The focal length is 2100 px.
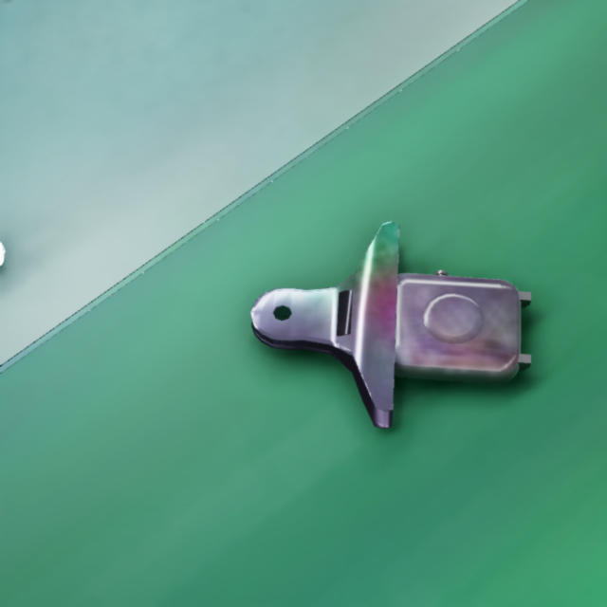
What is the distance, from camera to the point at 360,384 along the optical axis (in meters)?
0.691

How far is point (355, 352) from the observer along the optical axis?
0.683 meters

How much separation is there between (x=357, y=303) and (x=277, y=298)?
27mm

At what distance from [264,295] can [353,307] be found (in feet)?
0.100

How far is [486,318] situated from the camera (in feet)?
2.273

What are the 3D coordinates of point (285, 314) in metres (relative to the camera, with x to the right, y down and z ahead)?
(-0.006, 0.004, 0.702)

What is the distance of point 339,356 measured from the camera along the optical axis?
69.4 centimetres

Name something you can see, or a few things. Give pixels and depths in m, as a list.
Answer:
- clip [364,299]: 0.693 m

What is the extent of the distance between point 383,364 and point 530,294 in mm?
59

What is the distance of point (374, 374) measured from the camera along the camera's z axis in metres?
0.678

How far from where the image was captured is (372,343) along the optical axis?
2.244 ft

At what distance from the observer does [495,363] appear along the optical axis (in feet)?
2.246

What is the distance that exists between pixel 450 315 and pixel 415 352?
18 millimetres

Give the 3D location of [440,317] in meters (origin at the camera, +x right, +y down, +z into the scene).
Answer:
(0.045, 0.005, 0.692)

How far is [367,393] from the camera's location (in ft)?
2.263
